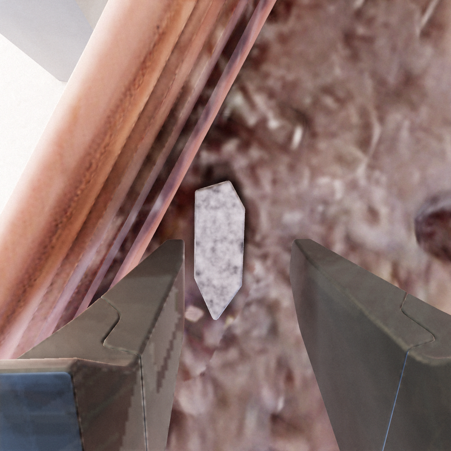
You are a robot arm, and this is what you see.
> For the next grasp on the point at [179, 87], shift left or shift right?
Left.
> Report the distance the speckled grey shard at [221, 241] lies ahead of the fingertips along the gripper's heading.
Roughly 0.7 inches.
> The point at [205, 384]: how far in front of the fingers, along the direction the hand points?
Roughly 0.4 inches.
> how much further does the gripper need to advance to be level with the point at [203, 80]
Roughly 0.8 inches.
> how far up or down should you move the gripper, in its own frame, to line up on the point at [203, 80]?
Up by 1.5 inches.
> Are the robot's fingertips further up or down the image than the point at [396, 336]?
Up.
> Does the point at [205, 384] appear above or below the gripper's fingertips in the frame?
Below.
